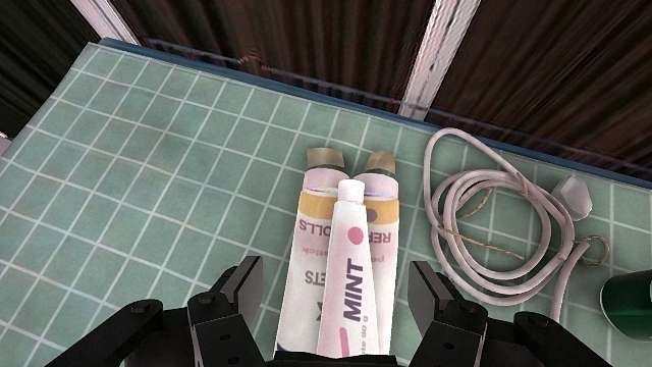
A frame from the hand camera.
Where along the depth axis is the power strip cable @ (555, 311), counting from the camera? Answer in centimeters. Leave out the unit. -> 29.3
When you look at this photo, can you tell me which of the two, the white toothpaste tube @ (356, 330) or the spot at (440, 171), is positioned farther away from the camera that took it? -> spot at (440, 171)
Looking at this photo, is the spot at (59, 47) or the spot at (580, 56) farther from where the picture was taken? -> spot at (59, 47)
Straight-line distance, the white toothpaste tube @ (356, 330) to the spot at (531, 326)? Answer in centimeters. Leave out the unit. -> 17.2
